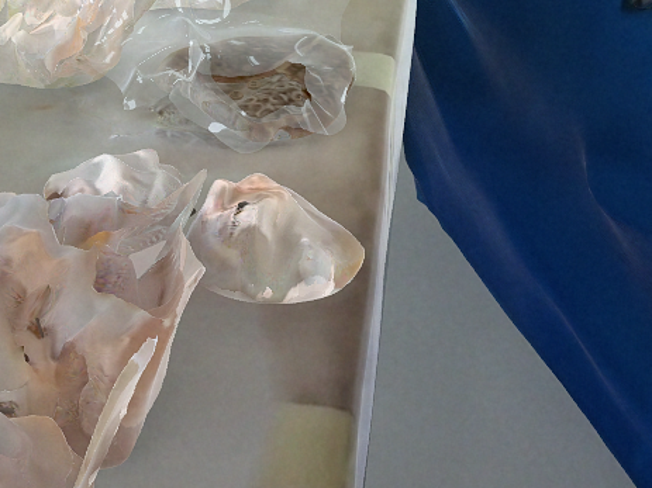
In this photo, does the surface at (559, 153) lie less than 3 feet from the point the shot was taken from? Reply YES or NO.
NO
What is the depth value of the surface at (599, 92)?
4.3 feet
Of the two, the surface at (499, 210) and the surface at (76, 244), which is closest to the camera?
The surface at (76, 244)
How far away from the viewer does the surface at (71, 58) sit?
2.3 feet
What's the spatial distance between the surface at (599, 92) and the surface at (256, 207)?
2.8 feet
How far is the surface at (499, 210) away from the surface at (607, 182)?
0.9 feet
